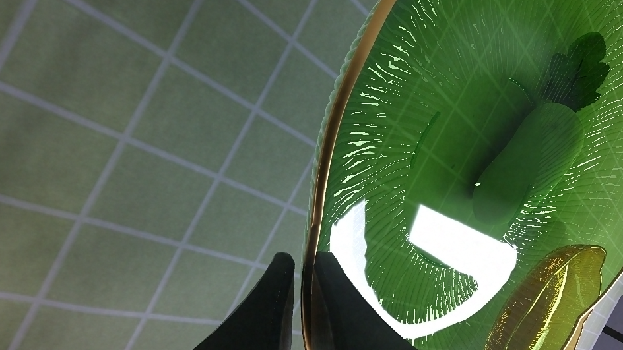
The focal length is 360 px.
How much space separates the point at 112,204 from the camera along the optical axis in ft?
0.52

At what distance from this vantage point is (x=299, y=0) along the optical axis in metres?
0.18

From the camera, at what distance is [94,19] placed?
0.439ft

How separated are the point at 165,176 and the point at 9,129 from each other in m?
0.06

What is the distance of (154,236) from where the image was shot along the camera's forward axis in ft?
0.57

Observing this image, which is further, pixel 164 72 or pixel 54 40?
pixel 164 72

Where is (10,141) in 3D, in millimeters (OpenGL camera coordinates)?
(-112, 13, -132)

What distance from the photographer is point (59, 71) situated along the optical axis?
13.3cm

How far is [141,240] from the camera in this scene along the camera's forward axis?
0.561 feet

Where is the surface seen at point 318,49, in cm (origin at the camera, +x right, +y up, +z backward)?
(0.4, 6.7, -19.1)

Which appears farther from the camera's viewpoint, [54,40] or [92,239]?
[92,239]

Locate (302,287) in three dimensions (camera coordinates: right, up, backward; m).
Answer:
(-0.003, -0.031, -0.100)

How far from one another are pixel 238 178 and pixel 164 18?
8.2cm

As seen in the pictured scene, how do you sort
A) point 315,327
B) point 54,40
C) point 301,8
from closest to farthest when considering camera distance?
point 315,327
point 54,40
point 301,8

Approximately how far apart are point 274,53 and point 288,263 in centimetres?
11.6

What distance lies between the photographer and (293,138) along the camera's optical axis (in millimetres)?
200

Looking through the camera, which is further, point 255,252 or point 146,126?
point 255,252

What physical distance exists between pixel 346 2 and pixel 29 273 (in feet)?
0.64

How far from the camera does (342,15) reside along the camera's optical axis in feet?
0.63

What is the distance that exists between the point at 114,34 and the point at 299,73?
0.286ft

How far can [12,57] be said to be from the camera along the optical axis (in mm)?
126

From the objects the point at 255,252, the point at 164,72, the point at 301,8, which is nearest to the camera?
the point at 164,72

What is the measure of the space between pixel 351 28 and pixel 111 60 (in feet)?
0.40
